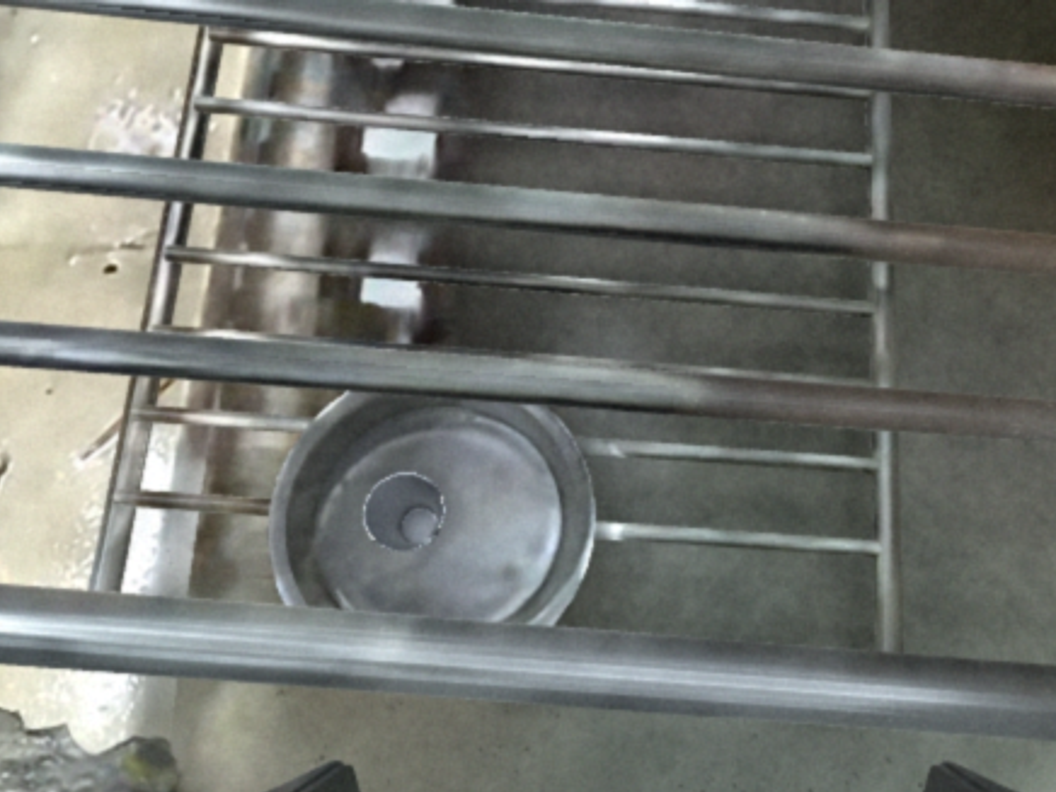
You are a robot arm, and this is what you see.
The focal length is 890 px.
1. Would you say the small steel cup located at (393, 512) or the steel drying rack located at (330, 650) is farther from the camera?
The small steel cup
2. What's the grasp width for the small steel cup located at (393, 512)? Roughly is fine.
6 centimeters
